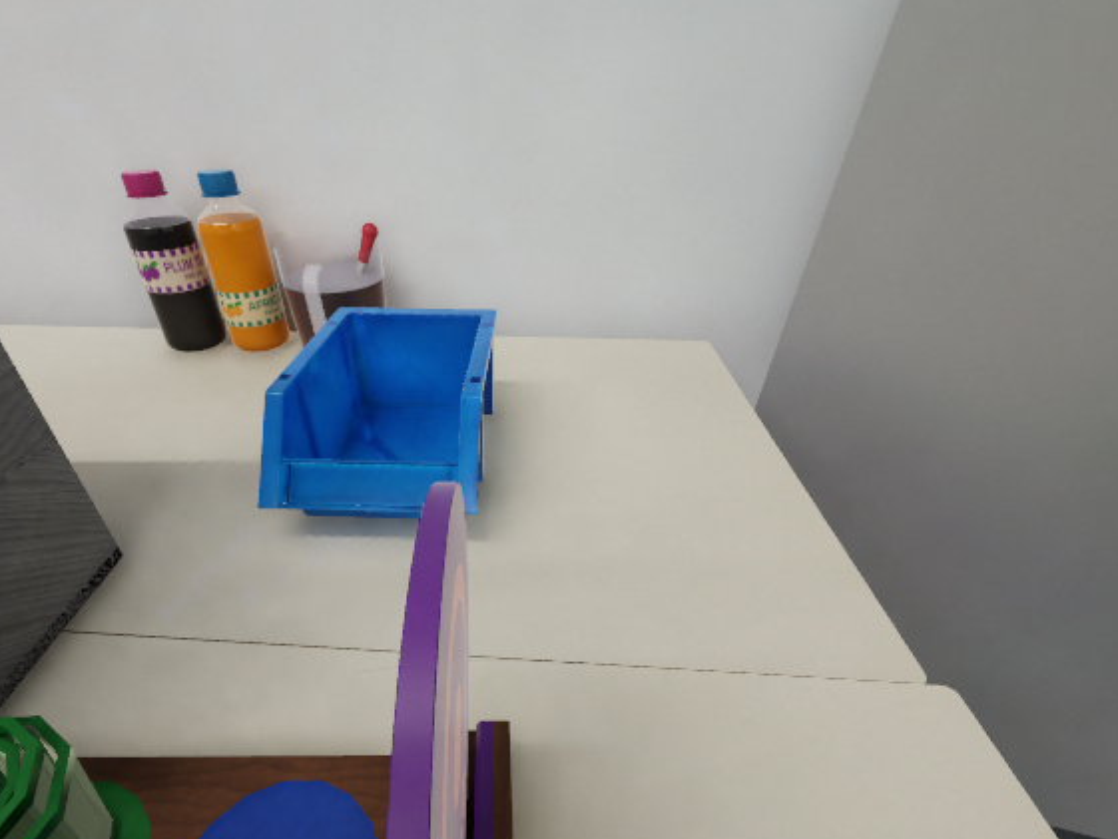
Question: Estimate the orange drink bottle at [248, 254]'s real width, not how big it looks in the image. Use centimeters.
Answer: Just about 5.5 cm.

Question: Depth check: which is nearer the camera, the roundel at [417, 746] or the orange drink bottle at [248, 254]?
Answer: The closer one is the roundel.

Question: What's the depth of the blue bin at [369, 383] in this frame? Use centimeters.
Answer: 43.1 cm from the camera.

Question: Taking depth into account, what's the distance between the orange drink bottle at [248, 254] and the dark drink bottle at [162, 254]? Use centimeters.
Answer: Estimated: 7.5 cm.

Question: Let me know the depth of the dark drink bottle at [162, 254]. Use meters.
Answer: Maybe 0.480 m.

